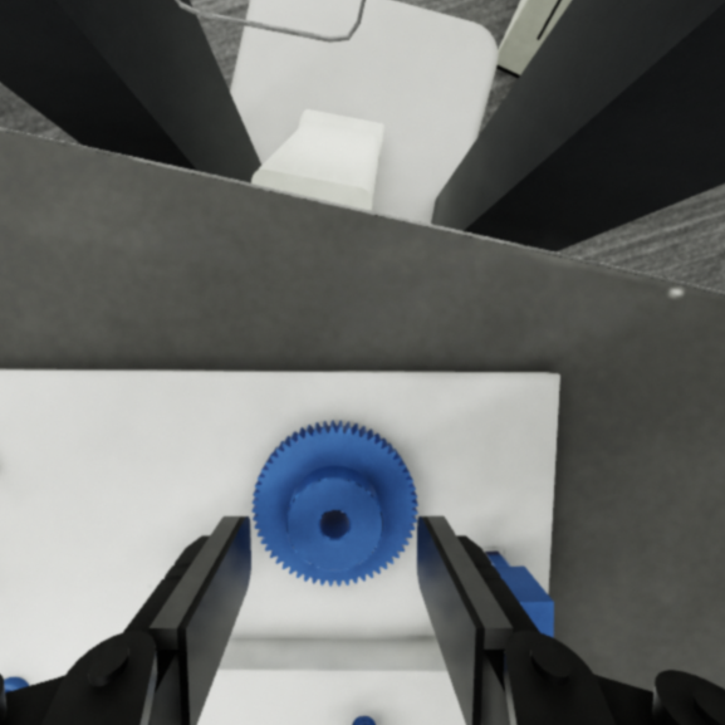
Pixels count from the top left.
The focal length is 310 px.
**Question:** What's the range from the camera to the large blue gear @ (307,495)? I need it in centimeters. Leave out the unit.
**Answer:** 10

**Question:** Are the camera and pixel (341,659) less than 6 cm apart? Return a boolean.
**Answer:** False

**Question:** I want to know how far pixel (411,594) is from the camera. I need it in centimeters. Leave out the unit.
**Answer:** 13

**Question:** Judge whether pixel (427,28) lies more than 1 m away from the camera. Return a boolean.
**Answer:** False

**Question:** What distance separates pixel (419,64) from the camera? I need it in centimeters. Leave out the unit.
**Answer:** 62

